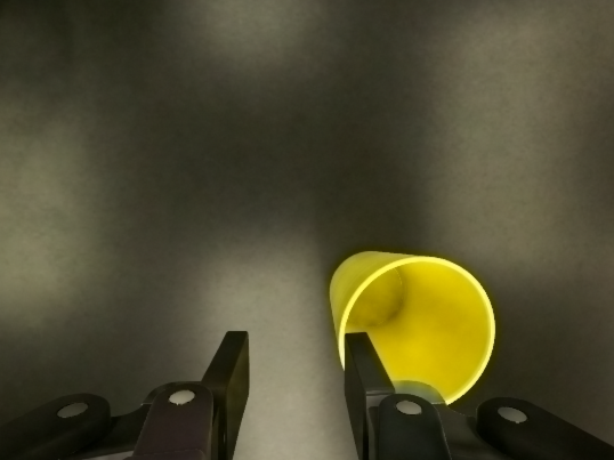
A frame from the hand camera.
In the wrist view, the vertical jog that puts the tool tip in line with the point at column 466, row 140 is 9.0 cm up.
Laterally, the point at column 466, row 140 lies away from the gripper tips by 11.5 cm to the right.
